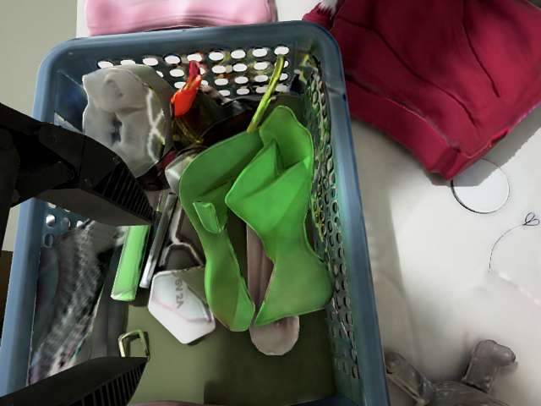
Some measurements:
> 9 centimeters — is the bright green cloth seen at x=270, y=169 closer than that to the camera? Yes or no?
No
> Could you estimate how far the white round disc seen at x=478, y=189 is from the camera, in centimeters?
28.3 centimeters
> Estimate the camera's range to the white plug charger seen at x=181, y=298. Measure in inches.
9.1 inches
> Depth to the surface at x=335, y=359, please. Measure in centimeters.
22.2 centimeters
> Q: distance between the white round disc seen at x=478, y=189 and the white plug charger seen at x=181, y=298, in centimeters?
26.8 centimeters
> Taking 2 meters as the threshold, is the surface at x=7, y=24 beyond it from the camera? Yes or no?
No
